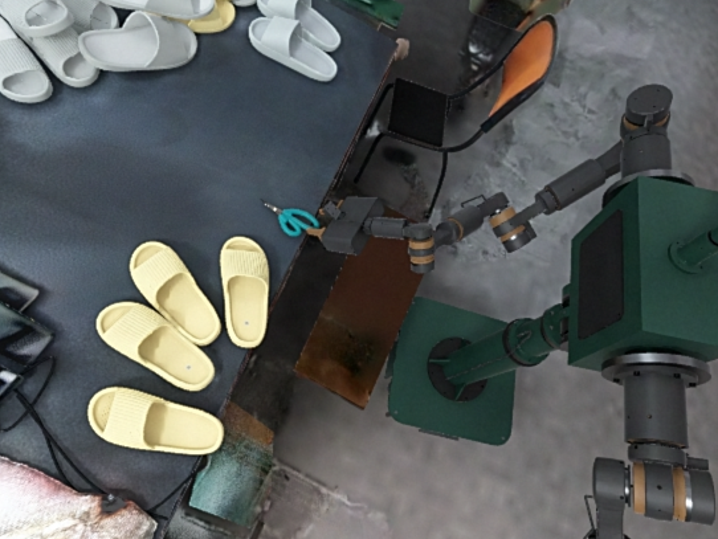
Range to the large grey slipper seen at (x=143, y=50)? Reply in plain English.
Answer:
The range from the camera to the large grey slipper seen at (x=143, y=50) is 110.1 centimeters.
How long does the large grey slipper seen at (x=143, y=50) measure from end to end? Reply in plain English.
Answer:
A ruler laid along the large grey slipper seen at (x=143, y=50) would read about 28.2 centimeters.
